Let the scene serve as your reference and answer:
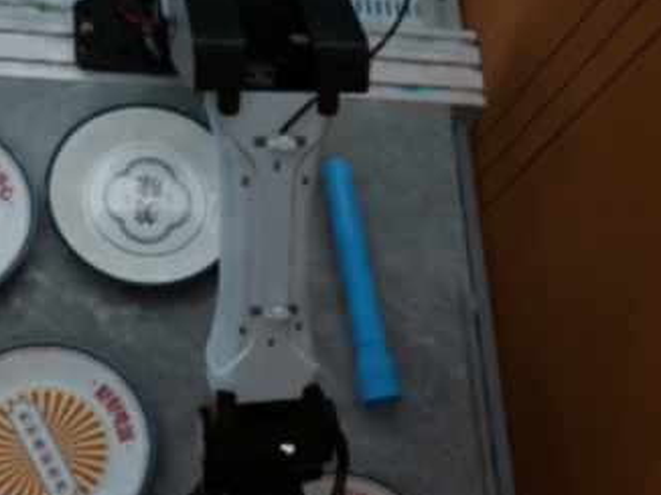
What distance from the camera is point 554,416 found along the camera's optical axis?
2.510 ft

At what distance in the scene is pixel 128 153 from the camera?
0.81 metres

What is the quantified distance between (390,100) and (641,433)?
42.8 cm

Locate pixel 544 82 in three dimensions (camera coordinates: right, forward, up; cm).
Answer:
(19.6, 81.6, 14.8)

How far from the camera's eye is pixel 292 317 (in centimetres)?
49.5

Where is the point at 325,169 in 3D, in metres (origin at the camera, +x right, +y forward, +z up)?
(-0.005, 0.840, 0.072)

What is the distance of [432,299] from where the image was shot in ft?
2.74

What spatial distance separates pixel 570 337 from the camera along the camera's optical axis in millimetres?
746

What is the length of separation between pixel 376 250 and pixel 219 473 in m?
0.37

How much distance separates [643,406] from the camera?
25.18 inches

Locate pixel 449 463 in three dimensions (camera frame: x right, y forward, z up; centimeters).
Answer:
(10.9, 77.8, -19.9)

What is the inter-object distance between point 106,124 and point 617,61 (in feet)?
1.44

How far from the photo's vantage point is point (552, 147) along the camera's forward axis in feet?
2.61

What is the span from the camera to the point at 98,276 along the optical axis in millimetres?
762

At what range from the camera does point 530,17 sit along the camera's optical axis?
0.85 meters
